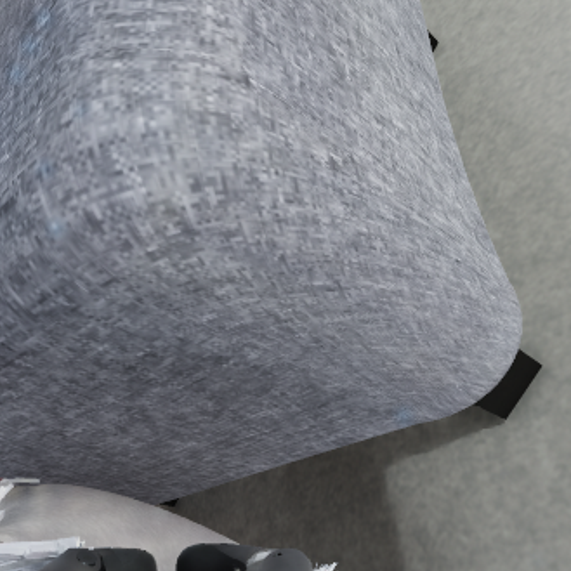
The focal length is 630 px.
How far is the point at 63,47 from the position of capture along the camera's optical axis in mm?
152

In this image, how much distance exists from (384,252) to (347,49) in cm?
7.1

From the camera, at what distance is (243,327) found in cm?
17.0

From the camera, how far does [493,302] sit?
21.2cm

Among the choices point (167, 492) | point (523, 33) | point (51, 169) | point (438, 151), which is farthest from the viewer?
point (523, 33)

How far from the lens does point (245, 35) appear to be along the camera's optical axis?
6.37 inches

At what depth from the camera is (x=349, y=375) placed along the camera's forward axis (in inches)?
7.92

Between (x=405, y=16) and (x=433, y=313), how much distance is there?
0.15 meters

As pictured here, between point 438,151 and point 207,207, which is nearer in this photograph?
point 207,207

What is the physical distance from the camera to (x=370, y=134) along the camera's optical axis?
0.19 meters

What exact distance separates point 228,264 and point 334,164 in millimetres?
37

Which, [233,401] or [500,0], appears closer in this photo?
[233,401]

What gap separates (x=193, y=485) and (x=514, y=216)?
1.261 ft

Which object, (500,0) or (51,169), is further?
(500,0)

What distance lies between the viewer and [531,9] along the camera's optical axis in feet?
2.10

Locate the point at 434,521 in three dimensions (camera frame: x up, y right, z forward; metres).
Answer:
(-0.183, 0.113, 0.488)

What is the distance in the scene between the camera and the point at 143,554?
0.503ft

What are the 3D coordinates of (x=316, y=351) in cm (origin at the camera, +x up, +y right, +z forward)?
(-2.0, 0.8, 18.7)

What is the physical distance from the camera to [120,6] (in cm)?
15.6

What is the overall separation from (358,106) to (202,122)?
6.7cm

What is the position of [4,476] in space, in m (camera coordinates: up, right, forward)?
(-0.080, -0.118, 0.245)

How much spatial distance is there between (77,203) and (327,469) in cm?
49.3

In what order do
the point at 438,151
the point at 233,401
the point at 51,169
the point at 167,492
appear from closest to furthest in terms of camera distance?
1. the point at 51,169
2. the point at 233,401
3. the point at 438,151
4. the point at 167,492
